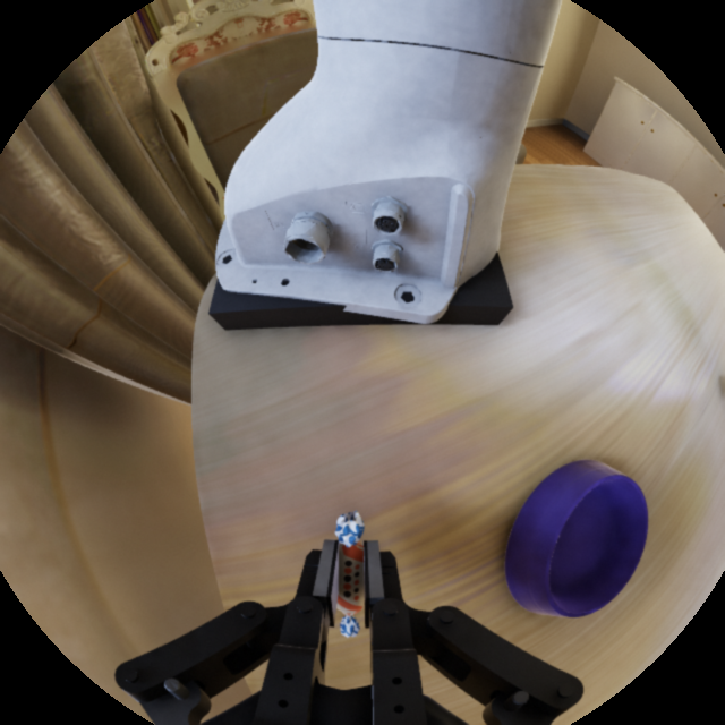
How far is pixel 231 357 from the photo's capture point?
0.194 metres

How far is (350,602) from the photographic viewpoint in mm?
96

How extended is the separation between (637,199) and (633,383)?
0.377 m

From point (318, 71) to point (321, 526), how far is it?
24.5cm

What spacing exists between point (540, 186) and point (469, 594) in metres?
0.409

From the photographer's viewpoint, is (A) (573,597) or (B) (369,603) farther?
(A) (573,597)

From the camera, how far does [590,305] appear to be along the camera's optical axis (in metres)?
0.200

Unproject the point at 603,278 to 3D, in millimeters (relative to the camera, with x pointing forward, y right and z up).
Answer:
(211, 243, 85)

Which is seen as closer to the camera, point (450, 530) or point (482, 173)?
point (482, 173)

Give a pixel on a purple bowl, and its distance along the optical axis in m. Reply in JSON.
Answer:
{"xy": [580, 538], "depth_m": 0.137}

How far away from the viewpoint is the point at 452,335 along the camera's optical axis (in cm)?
19.4

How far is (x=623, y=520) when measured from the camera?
0.416 ft

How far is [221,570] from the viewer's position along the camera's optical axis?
14.4 centimetres

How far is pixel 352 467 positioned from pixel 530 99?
0.220 m

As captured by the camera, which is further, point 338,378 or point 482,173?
point 338,378

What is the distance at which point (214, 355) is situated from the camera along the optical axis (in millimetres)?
195

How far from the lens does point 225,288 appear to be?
177mm

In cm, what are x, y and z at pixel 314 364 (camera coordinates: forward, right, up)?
(19.0, -3.2, -0.1)
